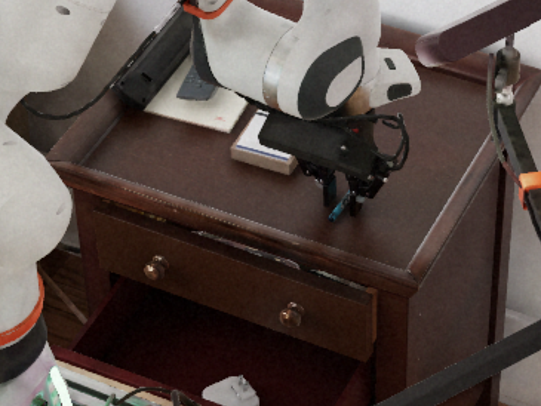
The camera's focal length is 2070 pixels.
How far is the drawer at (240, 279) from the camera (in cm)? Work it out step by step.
Physical size ≈ 38.2 cm
Edge pixels: (94, 228), (376, 327)
Size in the image = sqrt((376 - 94)^2 + (327 - 228)^2) = 299 px
Depth = focal length * physical size / size in the image = 2070 * 38.2 / 299 = 264.5 cm
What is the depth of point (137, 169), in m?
2.571
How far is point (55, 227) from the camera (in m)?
1.857
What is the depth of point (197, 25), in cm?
225.4
